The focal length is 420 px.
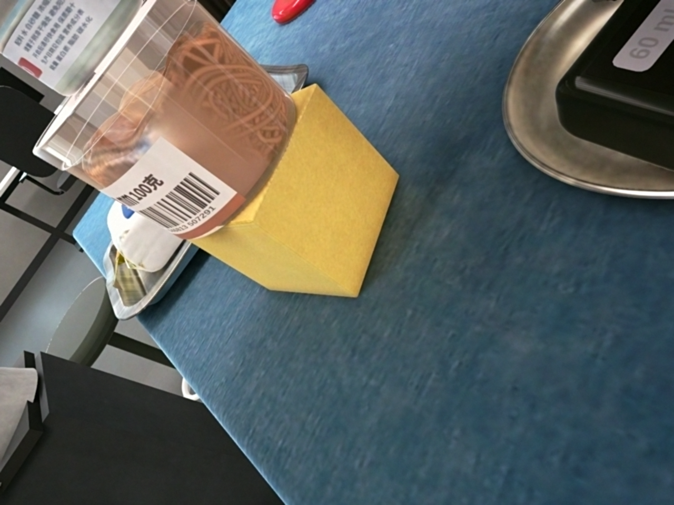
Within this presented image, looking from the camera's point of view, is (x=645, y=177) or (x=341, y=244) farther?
(x=341, y=244)

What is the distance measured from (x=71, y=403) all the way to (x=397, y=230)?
0.389 metres

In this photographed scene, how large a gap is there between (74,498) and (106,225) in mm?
320

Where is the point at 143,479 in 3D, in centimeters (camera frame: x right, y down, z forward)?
(-20.2, 23.7, 44.2)

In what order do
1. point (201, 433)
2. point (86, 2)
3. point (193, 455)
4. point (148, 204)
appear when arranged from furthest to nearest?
point (201, 433) > point (193, 455) > point (148, 204) > point (86, 2)

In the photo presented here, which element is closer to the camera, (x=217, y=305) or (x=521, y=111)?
(x=521, y=111)

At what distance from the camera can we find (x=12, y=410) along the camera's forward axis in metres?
0.382

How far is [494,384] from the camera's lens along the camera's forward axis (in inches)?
5.41

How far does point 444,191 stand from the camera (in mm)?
195

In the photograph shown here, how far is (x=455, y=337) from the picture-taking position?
0.508 ft

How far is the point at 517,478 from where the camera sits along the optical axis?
0.395ft

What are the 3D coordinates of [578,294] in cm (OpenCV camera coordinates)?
(7.7, 1.3, 13.5)

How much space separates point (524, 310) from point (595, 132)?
0.205 feet

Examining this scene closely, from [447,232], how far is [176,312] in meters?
0.214

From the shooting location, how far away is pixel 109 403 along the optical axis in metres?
0.457

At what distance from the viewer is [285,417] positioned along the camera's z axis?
189mm

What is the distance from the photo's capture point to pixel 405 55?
0.279 meters
